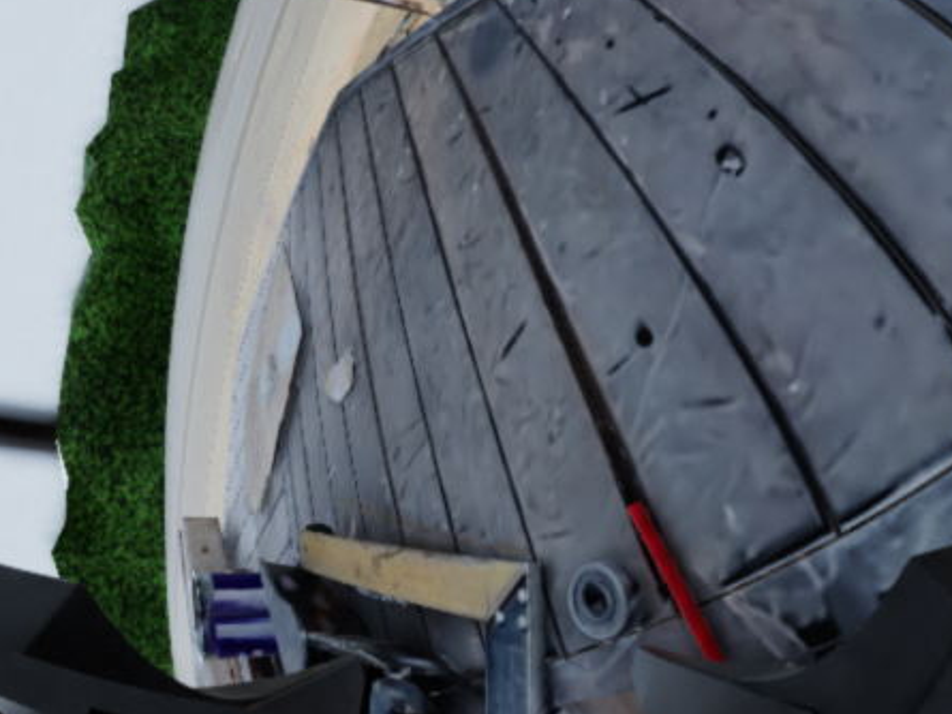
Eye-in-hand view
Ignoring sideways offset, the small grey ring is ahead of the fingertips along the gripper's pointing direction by 8.2 cm.
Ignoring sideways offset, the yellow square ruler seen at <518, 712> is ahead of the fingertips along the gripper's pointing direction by 8.8 cm.
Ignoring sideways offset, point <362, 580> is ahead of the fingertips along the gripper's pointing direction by 23.5 cm.
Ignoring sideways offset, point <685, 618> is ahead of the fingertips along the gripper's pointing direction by 5.7 cm.
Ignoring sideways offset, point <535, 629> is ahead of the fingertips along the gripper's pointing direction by 11.3 cm.
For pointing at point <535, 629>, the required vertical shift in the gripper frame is down.
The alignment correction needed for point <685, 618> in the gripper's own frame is 7.8 cm right and 4.9 cm down.
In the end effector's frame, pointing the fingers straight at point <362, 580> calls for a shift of 9.8 cm left and 18.8 cm down.
